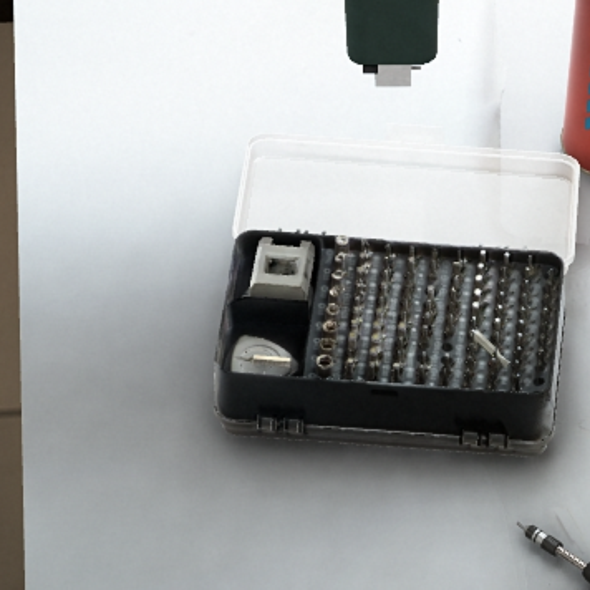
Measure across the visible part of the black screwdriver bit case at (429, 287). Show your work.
True size ≈ 16.3 cm
Edges: (229, 273), (565, 297)
Size in the image = √((565 − 229)² + (297 − 273)²) = 337 px
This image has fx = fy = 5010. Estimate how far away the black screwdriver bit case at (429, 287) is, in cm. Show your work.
Depth = focal length × true size / size in the image = 5010 × 16.3 / 337 = 242.3 cm
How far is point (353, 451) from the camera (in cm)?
237.8
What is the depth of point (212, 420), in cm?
239.0
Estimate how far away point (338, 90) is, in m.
2.546
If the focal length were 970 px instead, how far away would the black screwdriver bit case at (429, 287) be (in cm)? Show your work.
Depth = focal length × true size / size in the image = 970 × 16.3 / 337 = 46.9 cm
